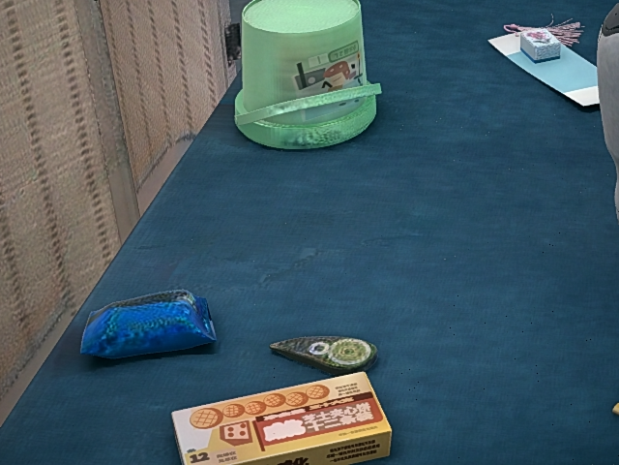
1. The blue snack packet near column 160, row 325 is how far from the camera, in cm? Digits only.
113
2. The spot at pixel column 596, row 425 and the tasseled blue card near column 581, row 85: which one is nearer to the camera?
spot at pixel column 596, row 425
3. What is the true 3D distance from the blue snack packet near column 160, row 325 to the small floral block near column 538, row 49, in cm? Digits only.
63
4. Work out how far the spot at pixel column 499, row 156 is from the camera's viewpoint. Use cm. Digits only.
139
5. Please tell me whether the green upturned bucket near column 326, row 75 or the spot at pixel column 255, row 409 is farther from the camera.
green upturned bucket near column 326, row 75
6. is the small floral block near column 538, row 49 behind the spot at pixel column 546, row 374 depth-wise
(yes/no)
Yes
